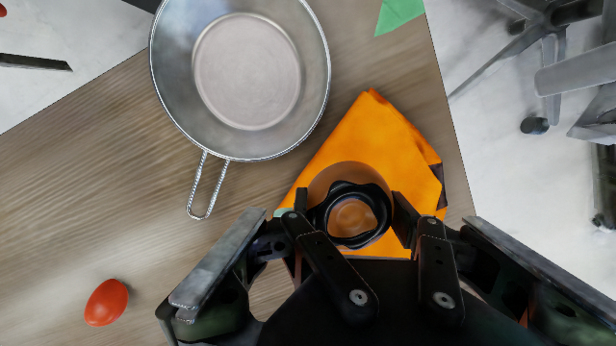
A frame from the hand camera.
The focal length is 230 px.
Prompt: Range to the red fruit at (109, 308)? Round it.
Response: It's roughly 25 cm from the lens.

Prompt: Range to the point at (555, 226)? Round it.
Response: It's roughly 106 cm from the lens.

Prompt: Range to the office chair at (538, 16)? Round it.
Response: It's roughly 63 cm from the lens.

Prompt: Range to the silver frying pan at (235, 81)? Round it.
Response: It's roughly 20 cm from the lens.

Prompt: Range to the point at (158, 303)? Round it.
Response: It's roughly 29 cm from the lens.

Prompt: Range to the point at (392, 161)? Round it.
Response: It's roughly 21 cm from the lens.

